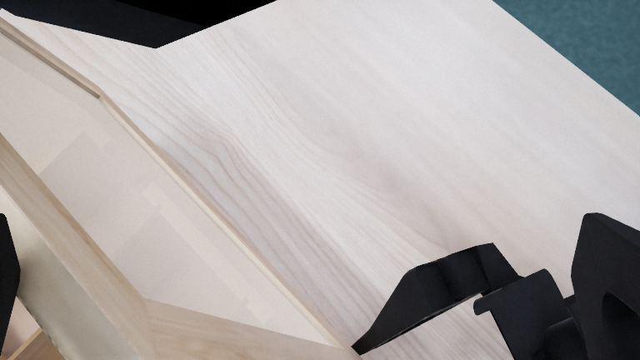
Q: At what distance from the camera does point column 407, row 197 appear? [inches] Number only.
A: 18
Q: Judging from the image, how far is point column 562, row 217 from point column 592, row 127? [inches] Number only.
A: 2
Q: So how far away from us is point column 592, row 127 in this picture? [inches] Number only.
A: 17
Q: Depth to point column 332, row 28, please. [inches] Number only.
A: 19
